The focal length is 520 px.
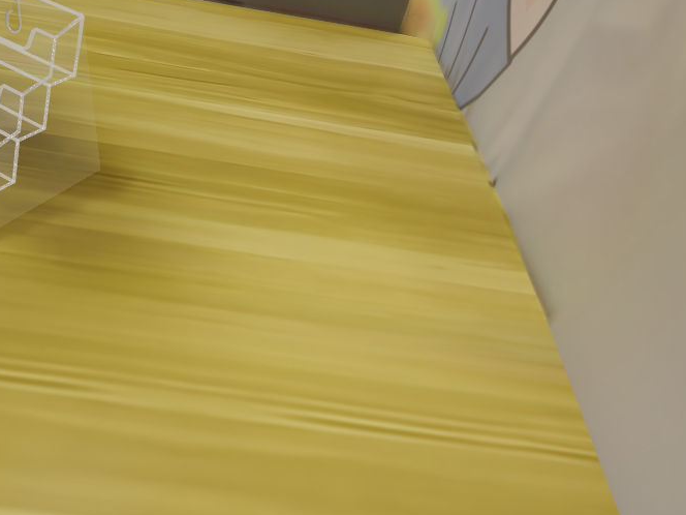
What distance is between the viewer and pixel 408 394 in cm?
24.8

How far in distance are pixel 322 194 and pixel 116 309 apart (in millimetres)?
161

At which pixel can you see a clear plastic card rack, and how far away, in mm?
(5, 140), 243 mm

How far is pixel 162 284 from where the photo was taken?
0.854 ft

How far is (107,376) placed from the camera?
21.4 centimetres

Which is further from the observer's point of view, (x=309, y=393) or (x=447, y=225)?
(x=447, y=225)

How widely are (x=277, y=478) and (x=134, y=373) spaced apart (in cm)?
7.8

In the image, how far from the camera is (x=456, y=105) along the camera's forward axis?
1.640 feet

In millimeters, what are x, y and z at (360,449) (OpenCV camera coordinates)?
(7, 82, 220)

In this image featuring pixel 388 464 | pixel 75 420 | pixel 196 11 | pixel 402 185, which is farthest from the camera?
pixel 196 11

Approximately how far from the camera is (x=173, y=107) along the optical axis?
0.394 m

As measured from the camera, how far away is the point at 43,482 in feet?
0.577

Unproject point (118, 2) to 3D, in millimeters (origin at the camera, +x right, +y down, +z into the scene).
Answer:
(-233, -264, 524)

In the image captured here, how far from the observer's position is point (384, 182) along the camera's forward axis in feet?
1.245

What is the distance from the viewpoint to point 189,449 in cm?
20.0

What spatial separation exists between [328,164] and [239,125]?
0.254ft

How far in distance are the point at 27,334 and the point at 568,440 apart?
0.834 ft

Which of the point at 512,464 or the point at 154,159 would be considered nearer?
the point at 512,464
